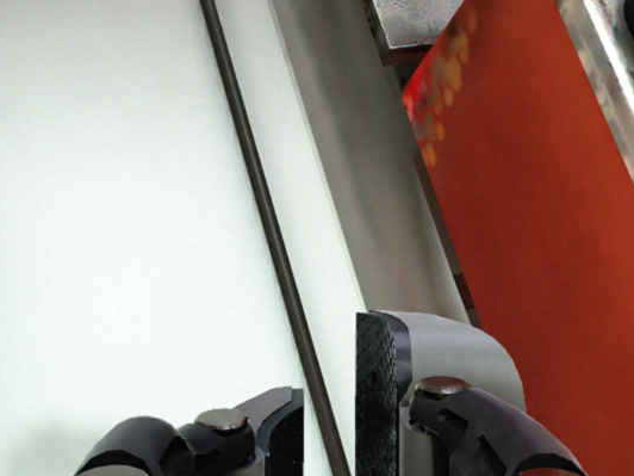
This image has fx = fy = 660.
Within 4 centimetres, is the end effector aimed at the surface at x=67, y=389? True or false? False.
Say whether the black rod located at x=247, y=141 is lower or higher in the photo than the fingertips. Higher.
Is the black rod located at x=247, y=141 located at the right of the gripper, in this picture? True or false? False.
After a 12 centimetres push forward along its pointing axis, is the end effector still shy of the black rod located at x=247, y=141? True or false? False.
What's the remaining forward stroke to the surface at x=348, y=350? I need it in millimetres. 73
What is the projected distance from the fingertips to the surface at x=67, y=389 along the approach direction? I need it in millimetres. 47
